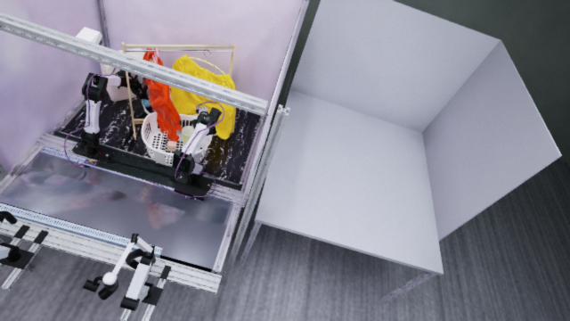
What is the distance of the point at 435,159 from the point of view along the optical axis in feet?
8.436

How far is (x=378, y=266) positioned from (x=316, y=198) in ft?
3.652

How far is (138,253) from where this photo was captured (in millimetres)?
1371

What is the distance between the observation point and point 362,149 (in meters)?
2.588

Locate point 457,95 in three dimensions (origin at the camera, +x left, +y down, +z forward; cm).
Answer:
(-133.5, -50.0, 254.7)

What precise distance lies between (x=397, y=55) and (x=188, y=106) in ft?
5.125

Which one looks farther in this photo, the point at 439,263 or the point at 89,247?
the point at 439,263

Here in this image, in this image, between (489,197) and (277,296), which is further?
(277,296)

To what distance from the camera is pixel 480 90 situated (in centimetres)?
227.8

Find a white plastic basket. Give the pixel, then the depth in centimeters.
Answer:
[149,118], 202.3 centimeters

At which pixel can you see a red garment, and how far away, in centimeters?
(161, 91), 183.8 centimeters

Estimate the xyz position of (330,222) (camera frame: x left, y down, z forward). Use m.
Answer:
(-0.292, 0.394, 2.090)

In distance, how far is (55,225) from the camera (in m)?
1.642

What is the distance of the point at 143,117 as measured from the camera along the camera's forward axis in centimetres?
220.5

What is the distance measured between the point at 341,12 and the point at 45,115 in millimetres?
1969

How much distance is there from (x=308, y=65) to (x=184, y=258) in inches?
67.52

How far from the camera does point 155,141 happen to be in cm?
209.8

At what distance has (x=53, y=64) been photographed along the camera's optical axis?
184.0 centimetres

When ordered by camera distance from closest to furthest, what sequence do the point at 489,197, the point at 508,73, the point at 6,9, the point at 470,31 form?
the point at 6,9 → the point at 489,197 → the point at 508,73 → the point at 470,31
